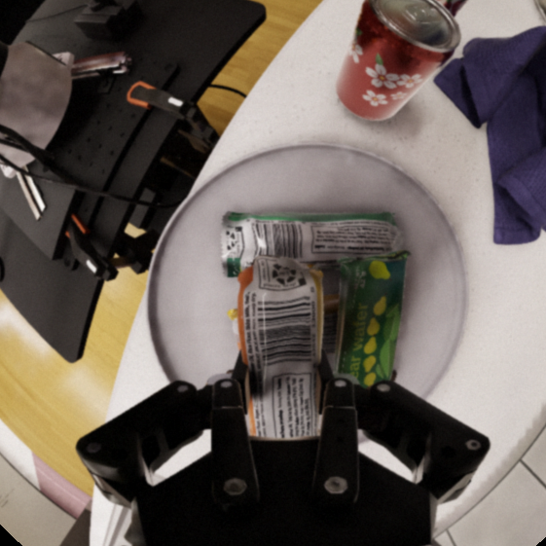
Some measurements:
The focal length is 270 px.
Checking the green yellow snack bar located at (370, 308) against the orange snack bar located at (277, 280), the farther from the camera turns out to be the green yellow snack bar.
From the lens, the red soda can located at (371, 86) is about 12.7 cm away.
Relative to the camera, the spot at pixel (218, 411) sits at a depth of 8.2 cm.
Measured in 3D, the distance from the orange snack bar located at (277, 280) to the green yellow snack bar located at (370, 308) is 6.6 cm.
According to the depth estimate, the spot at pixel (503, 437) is 22.5 cm from the camera.
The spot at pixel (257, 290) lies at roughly 12.2 cm from the camera.
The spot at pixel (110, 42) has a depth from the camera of 23.9 cm.
